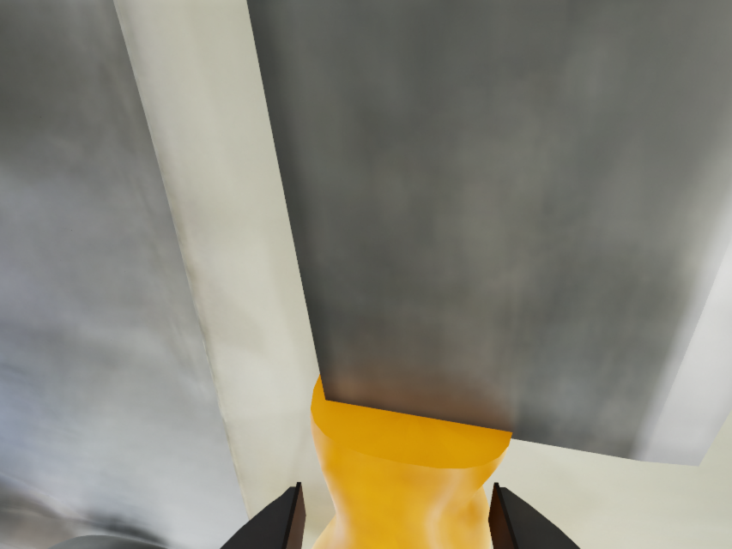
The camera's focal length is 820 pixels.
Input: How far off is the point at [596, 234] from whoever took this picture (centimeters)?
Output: 6.7 cm.
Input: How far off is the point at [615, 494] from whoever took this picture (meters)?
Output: 0.158 m.
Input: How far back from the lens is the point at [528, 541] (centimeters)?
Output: 11.7 cm.
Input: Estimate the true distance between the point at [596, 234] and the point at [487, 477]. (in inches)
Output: 2.0 in.
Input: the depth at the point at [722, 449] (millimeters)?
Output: 134 mm.
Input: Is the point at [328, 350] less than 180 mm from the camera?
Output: Yes.
